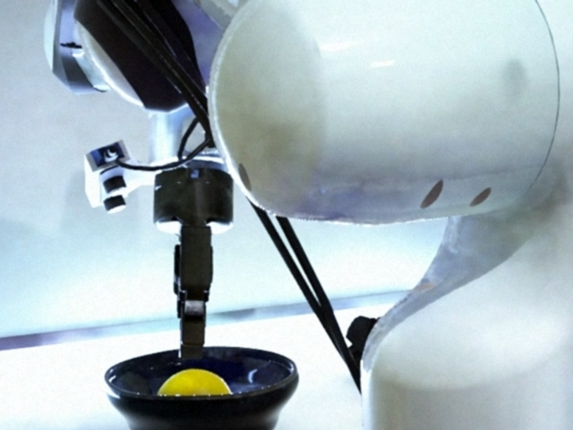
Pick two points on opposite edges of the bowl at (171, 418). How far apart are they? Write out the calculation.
True span ≈ 16.8 cm
Edges: (107, 398), (291, 398)
Span in the image = 291 − 107 = 184 px
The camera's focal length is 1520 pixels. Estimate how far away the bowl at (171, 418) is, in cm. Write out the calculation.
Depth = focal length × true span ÷ span in the image = 1520 × 16.8 ÷ 184 = 138.8 cm
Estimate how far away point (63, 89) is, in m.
1.68
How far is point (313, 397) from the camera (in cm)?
159.2
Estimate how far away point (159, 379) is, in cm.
150.6
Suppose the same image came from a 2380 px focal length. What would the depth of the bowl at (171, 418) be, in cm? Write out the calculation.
Depth = focal length × true span ÷ span in the image = 2380 × 16.8 ÷ 184 = 217.3 cm
